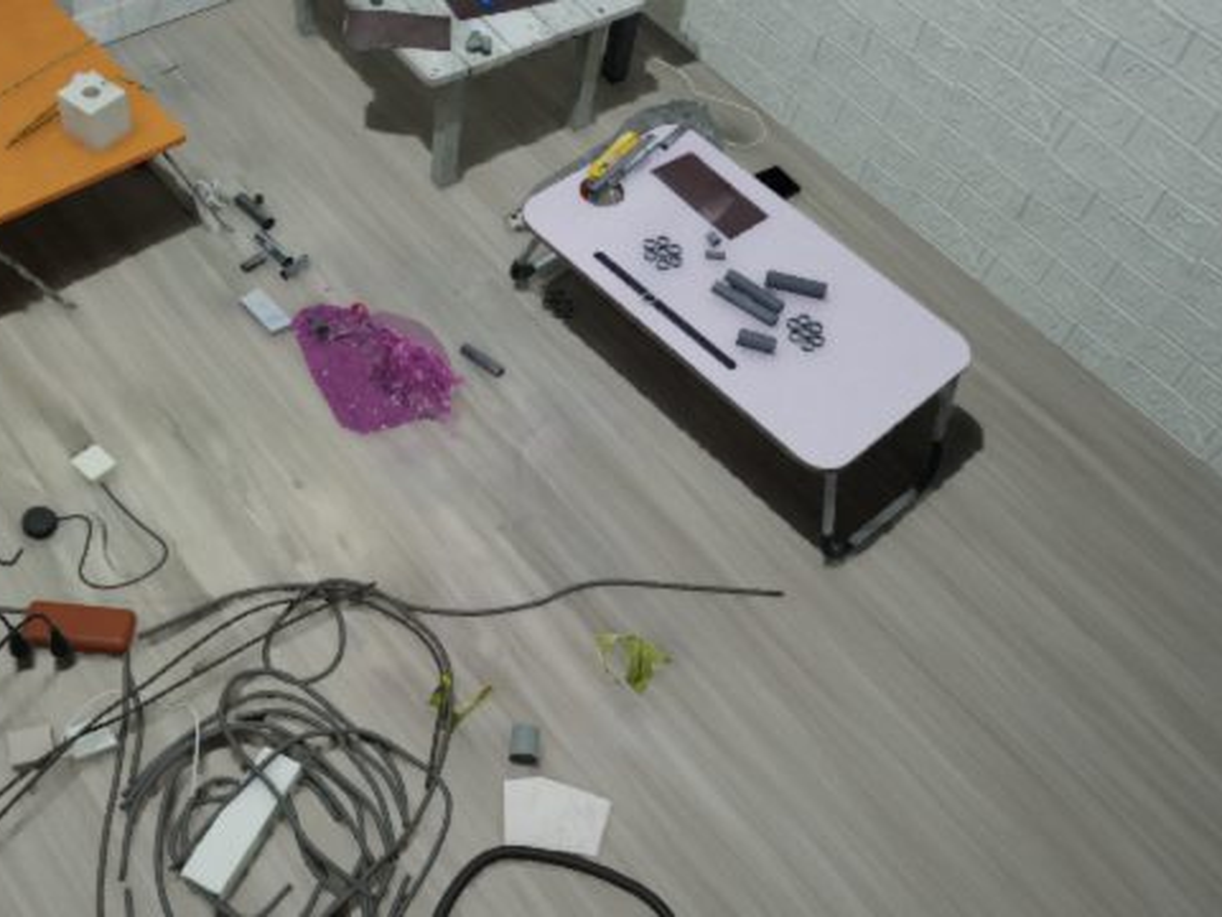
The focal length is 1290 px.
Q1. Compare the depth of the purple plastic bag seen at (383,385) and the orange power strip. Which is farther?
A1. The purple plastic bag.

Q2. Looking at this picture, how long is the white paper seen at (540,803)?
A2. 15 cm.

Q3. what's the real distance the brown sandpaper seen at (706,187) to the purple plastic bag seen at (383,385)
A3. 68 cm.

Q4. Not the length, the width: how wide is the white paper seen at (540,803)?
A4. 10 cm.

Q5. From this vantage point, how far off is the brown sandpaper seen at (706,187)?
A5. 231 cm.

